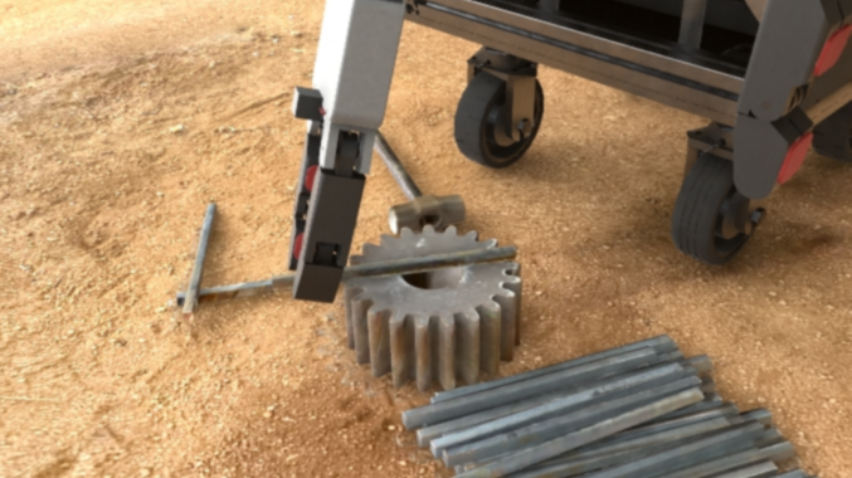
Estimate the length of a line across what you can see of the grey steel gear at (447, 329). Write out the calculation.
True size ≈ 17.7 cm
Edges: (347, 342), (520, 320)
Size in pixels = sqrt((520 - 347)^2 + (342 - 320)^2) = 174 px
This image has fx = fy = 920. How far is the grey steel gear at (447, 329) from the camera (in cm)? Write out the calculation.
Depth = focal length * true size / size in pixels = 920 * 17.7 / 174 = 93.6 cm
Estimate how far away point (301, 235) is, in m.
0.931
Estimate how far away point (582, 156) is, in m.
1.282
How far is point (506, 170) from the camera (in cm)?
125.9
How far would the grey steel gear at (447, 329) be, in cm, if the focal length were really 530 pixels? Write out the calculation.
Depth = focal length * true size / size in pixels = 530 * 17.7 / 174 = 53.9 cm
